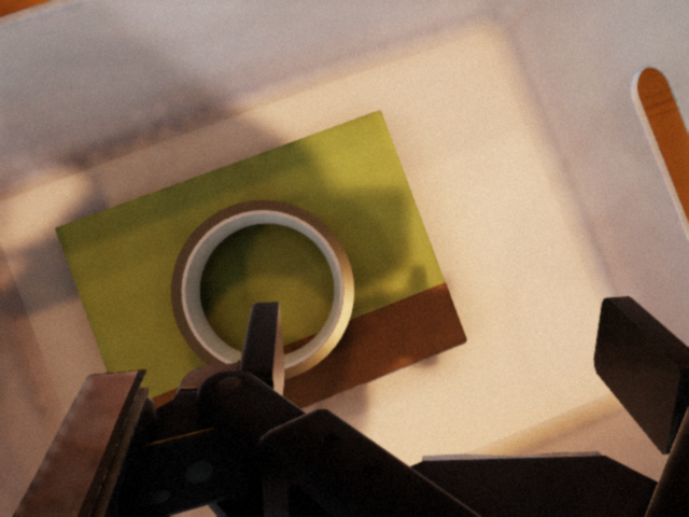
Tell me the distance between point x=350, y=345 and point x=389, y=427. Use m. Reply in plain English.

Point x=350, y=345 and point x=389, y=427 sit about 0.073 m from each other.

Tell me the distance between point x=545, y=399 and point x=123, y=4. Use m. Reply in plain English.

Point x=545, y=399 and point x=123, y=4 sit about 0.328 m from each other.

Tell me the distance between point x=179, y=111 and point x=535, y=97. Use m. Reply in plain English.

Point x=179, y=111 and point x=535, y=97 sit about 0.225 m from each other.

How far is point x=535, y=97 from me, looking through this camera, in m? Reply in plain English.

The depth of point x=535, y=97 is 0.399 m.

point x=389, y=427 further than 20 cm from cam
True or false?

True.

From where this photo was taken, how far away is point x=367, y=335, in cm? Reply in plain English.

In camera coordinates, point x=367, y=335 has a depth of 35.5 cm.

